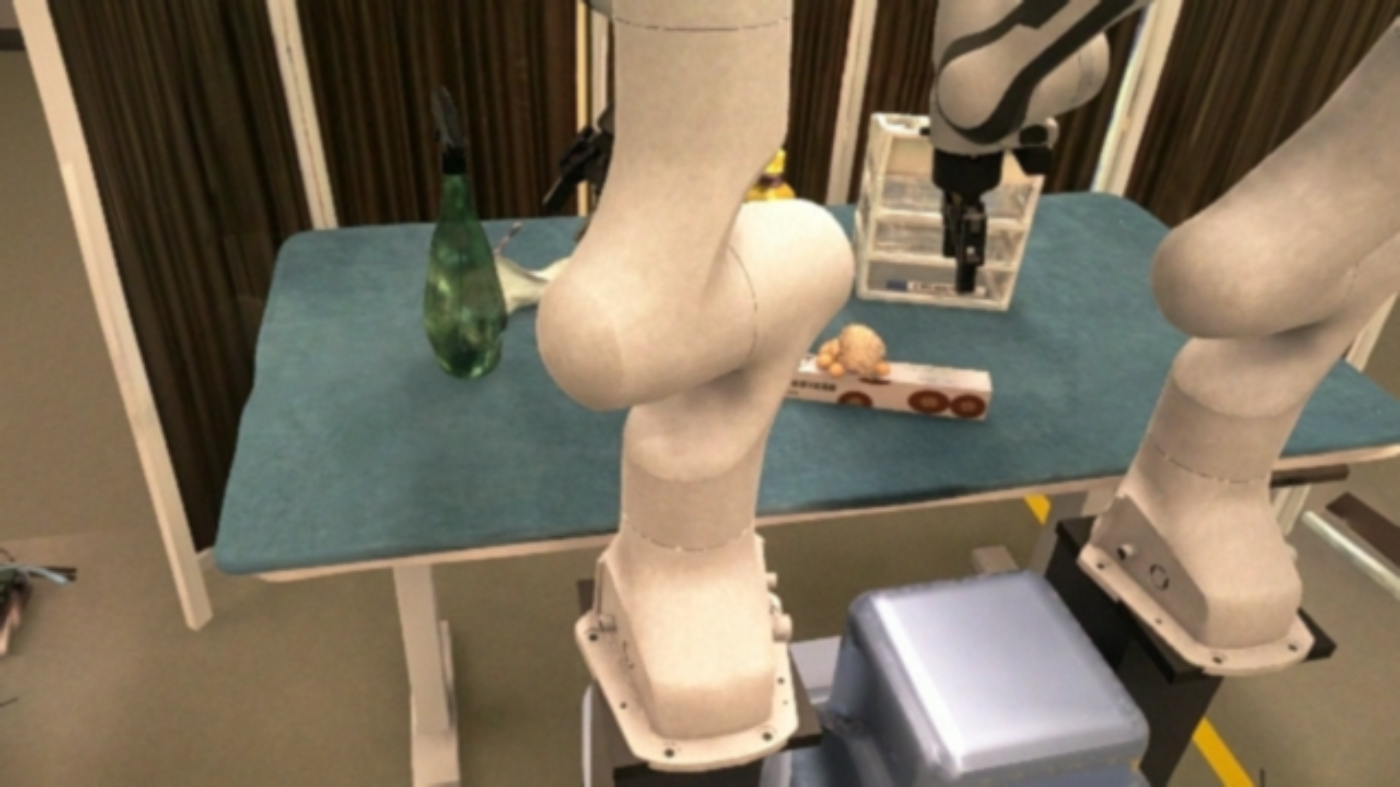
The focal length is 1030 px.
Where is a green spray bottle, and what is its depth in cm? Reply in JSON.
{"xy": [462, 313], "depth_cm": 116.1}
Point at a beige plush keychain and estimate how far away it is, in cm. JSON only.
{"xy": [856, 350], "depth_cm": 118.0}
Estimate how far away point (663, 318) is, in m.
0.644
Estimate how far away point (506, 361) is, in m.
1.264
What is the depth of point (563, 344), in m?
0.647
